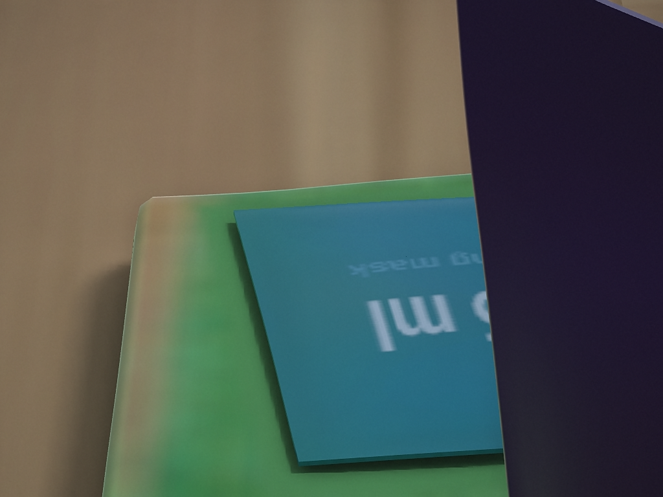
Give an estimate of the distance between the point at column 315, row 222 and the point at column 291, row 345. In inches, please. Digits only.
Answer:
1.9
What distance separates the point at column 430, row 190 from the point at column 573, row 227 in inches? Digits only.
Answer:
8.1
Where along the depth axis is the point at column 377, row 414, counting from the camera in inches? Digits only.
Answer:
22.4
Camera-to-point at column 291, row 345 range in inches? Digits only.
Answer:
23.2
